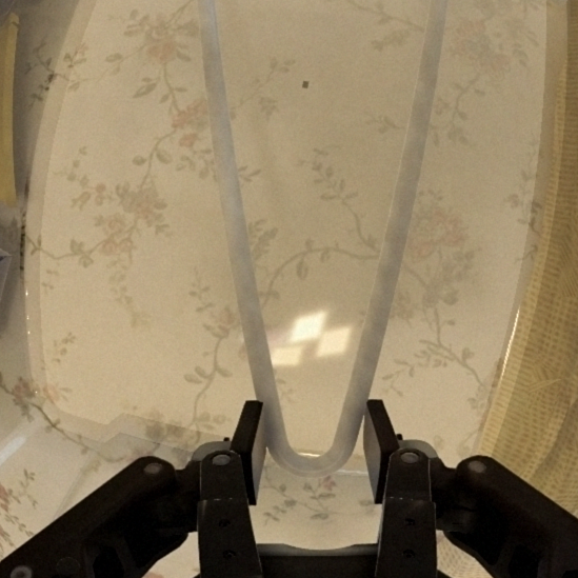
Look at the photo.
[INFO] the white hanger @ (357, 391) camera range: 135 mm
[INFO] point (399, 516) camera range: 70 mm
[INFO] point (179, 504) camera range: 91 mm
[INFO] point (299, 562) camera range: 66 mm
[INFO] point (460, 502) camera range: 87 mm
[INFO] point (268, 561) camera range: 67 mm
